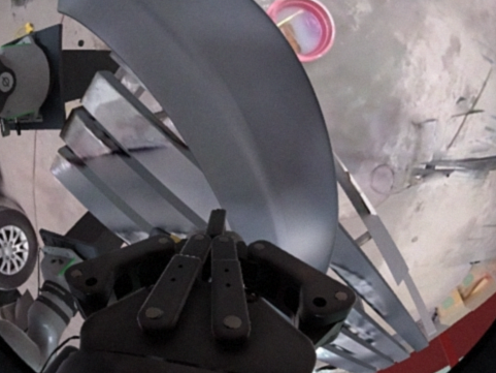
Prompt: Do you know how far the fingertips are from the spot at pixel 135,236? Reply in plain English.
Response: My estimate: 9.2in.

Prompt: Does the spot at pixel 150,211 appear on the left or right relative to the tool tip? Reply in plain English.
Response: I'm going with left.

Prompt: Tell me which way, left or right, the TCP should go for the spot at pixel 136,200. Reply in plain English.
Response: For the spot at pixel 136,200, it's left.

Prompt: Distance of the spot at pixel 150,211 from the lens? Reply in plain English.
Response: The spot at pixel 150,211 sits about 12.7in away.

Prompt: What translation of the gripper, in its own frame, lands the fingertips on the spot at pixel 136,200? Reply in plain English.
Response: Move the gripper 5.1in left, 1.8in down and 5.4in forward.

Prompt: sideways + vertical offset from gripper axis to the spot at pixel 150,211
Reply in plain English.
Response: To line the gripper up with the spot at pixel 150,211 in its own frame, it should move 4.4in left and 2.4in down.

